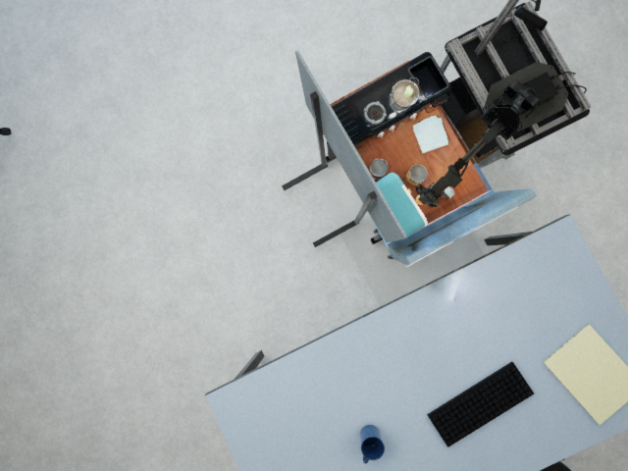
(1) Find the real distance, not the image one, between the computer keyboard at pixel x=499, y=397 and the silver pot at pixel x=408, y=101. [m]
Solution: roughly 1.11 m
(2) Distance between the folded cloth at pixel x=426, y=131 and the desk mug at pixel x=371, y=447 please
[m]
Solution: roughly 1.18 m
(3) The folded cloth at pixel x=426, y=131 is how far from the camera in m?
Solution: roughly 1.44 m
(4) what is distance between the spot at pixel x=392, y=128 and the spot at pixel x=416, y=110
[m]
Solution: roughly 0.11 m
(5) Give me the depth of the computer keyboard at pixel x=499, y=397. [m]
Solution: roughly 1.33 m
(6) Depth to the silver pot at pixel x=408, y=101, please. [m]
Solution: roughly 1.40 m
